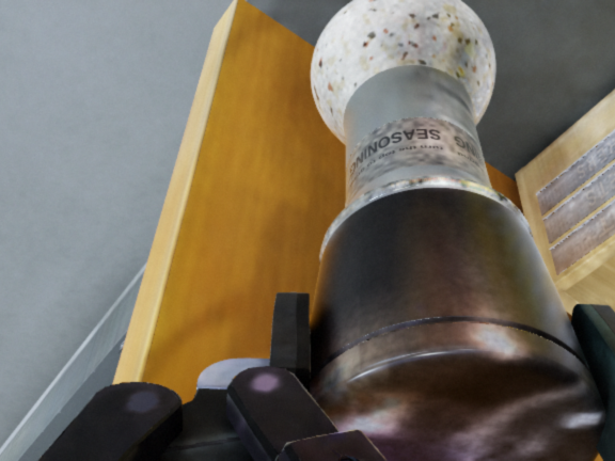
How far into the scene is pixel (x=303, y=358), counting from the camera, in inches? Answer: Approx. 5 inches
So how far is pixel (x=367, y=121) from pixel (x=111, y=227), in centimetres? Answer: Approx. 26 centimetres
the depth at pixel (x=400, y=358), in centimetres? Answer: Approx. 13 centimetres
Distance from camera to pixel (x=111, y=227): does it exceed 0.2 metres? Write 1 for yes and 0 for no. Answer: 1
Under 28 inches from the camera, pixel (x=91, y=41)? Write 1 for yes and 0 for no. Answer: 1
